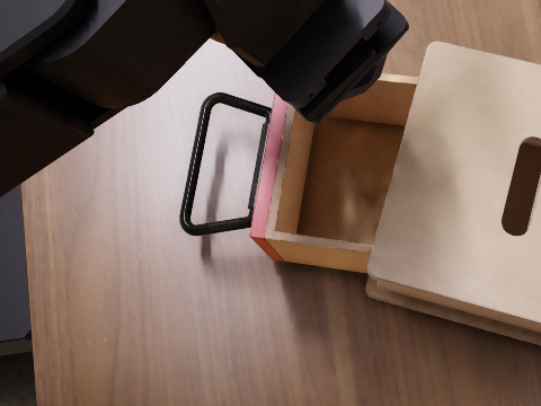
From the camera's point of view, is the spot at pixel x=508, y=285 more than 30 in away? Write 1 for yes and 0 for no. 0
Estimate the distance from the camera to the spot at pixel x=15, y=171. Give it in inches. Depth: 13.9 in.
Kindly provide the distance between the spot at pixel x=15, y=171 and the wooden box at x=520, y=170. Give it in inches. Roughly 14.5 in.
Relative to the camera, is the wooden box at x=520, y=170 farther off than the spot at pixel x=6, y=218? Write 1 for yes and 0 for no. 0
